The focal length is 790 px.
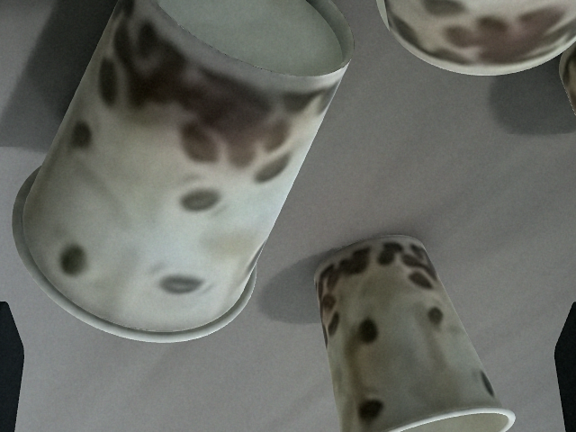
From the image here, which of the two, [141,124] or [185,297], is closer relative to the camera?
[141,124]

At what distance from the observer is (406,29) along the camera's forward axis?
19.1cm

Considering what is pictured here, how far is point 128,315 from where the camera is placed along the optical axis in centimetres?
21.9

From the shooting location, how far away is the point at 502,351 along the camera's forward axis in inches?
21.77

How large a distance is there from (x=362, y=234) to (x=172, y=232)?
0.17 meters

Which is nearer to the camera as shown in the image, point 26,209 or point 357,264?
point 26,209

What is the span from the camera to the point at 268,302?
40.2 centimetres

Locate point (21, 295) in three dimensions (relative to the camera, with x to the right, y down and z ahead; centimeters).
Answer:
(-11.5, 3.4, 33.9)

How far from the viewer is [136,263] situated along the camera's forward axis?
0.21 m

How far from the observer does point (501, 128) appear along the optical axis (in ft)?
1.04

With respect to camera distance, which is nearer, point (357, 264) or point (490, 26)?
point (490, 26)

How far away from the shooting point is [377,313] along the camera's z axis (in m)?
0.34

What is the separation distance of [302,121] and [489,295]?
30.1cm

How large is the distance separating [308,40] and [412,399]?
17.4 centimetres

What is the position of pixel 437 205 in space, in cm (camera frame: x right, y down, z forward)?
(6.7, -0.5, 35.7)

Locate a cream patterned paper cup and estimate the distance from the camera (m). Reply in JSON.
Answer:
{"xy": [203, 132], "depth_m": 0.182}

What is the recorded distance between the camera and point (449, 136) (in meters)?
0.31

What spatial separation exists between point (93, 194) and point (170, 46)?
4.8 centimetres
